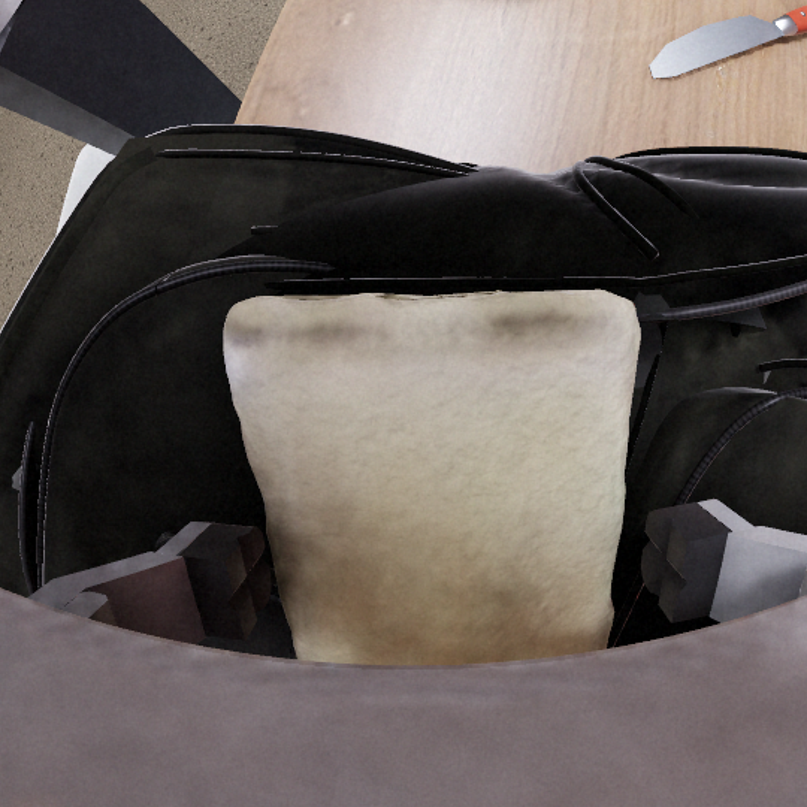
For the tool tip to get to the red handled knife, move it 5.7 inches right, 7.7 inches up and 5.4 inches forward.
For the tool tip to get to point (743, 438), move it 2.7 inches right, 0.7 inches up and 0.4 inches forward.
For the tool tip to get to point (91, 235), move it 3.5 inches left, 2.7 inches up and 0.5 inches forward.
